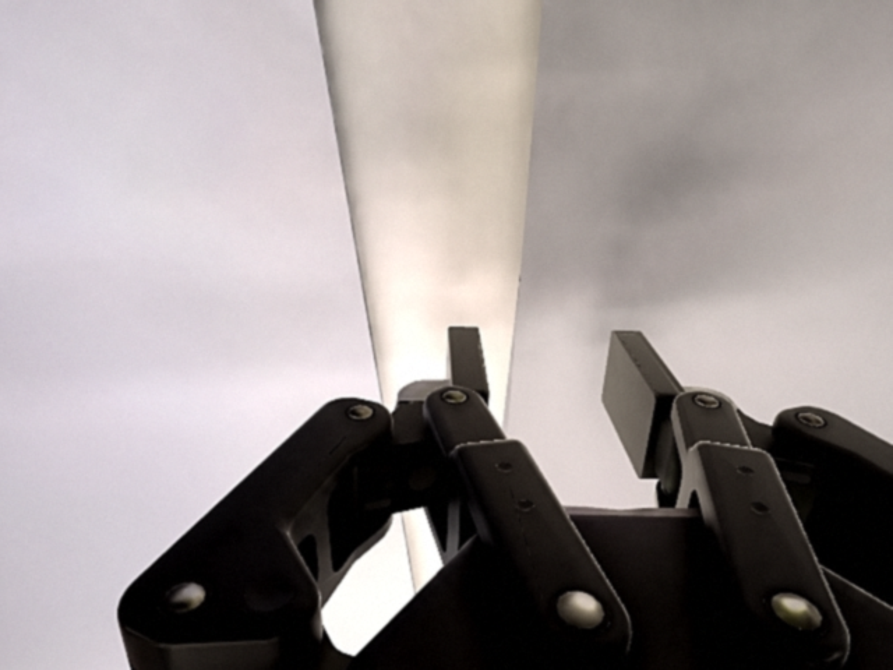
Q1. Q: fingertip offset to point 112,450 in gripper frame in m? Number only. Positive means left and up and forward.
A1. [0.136, -0.043, 0.022]

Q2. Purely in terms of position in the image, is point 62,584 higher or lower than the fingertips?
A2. lower

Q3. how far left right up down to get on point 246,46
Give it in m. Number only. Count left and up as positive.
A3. [0.076, 0.078]

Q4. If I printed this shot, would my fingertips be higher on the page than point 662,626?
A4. yes

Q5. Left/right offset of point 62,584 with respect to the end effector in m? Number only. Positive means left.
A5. 0.168

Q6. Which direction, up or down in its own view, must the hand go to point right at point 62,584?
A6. down

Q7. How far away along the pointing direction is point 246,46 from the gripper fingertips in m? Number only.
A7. 0.020

